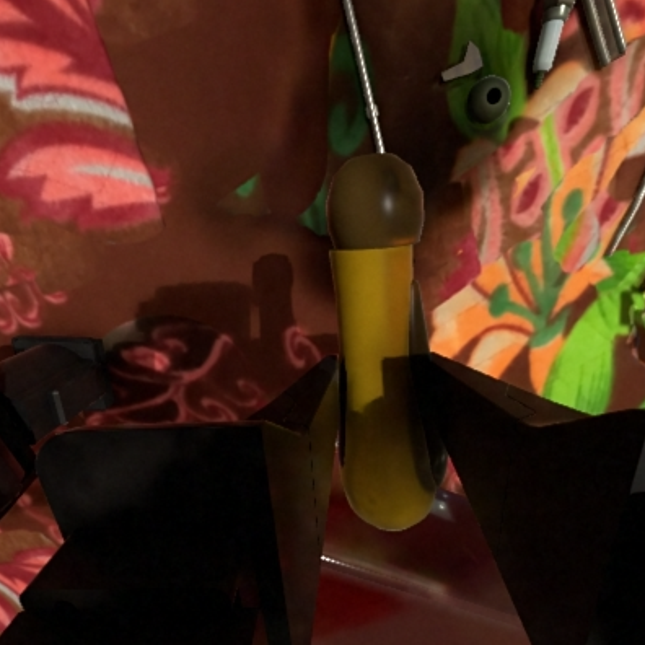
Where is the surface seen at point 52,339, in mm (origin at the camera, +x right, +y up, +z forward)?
(-205, -9, 247)

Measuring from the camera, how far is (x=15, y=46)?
0.612ft

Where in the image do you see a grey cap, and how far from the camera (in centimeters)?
[486, 85], 16.8 centimeters

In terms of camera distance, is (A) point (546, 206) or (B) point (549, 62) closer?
(B) point (549, 62)

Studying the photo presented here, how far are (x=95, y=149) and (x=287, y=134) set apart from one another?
0.429ft

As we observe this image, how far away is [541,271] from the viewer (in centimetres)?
21.2

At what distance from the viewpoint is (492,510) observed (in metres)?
0.068

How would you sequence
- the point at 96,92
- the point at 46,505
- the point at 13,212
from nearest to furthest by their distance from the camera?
the point at 96,92 → the point at 13,212 → the point at 46,505

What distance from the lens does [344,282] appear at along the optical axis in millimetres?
85

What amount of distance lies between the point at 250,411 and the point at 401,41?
0.287 metres

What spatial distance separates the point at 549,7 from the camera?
151 mm

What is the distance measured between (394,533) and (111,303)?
0.272 m

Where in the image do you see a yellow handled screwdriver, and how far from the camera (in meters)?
(396, 427), 0.092 meters

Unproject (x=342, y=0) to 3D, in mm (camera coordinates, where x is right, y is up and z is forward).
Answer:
(14, 192, 165)

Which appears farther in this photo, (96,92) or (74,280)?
(74,280)

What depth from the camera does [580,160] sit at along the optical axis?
0.185 meters

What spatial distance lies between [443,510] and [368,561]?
94 millimetres

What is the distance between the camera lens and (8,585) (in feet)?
1.228

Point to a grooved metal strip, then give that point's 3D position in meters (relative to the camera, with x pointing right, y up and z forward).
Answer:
(601, 5), at (0.162, 0.184, 0.154)

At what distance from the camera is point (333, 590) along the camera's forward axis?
0.664 feet
